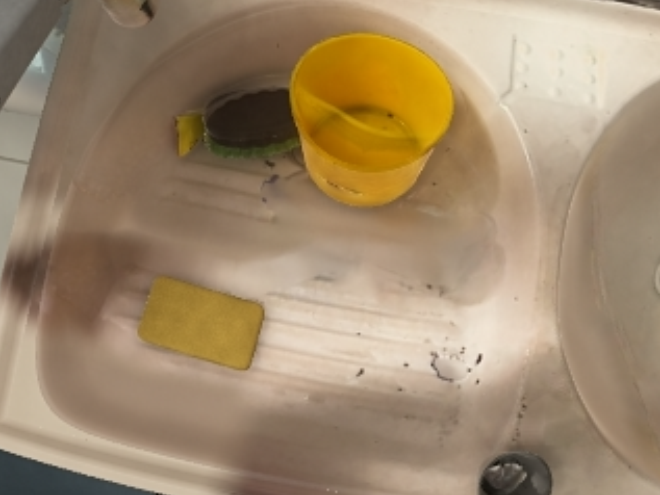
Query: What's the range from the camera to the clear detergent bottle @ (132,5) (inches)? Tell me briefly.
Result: 24.1 inches, roughly.
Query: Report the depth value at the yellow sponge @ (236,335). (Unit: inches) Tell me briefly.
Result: 26.7 inches, roughly.
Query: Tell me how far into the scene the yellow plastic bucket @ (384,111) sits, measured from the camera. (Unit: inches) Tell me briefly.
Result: Depth: 31.4 inches.
